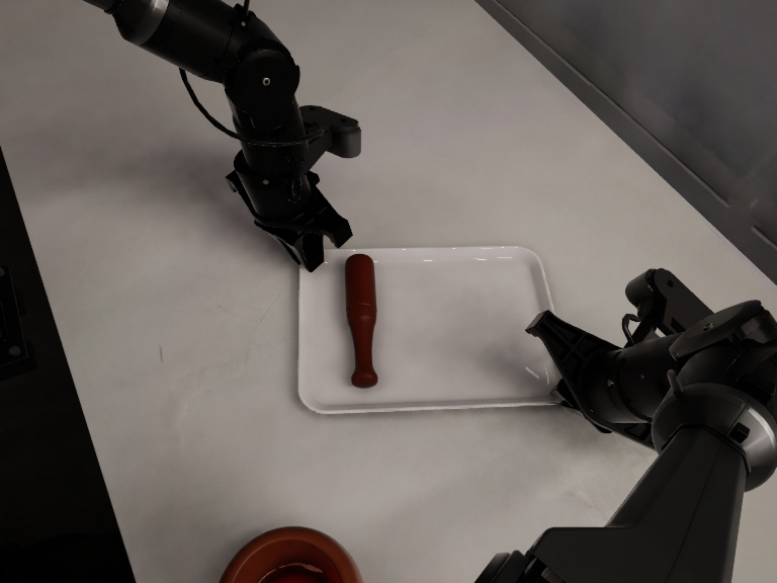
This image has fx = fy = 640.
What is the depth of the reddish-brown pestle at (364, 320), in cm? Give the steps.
True size ≈ 2.8 cm
Edges: (347, 321), (376, 320)
Apparent size = √((376 - 347)² + (321 - 320)²) = 29 px
Distance from the camera = focal length · true size / apparent size = 640 · 2.8 / 29 = 61.8 cm
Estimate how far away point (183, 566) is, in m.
0.513
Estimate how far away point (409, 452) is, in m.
0.575
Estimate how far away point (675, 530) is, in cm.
23.5
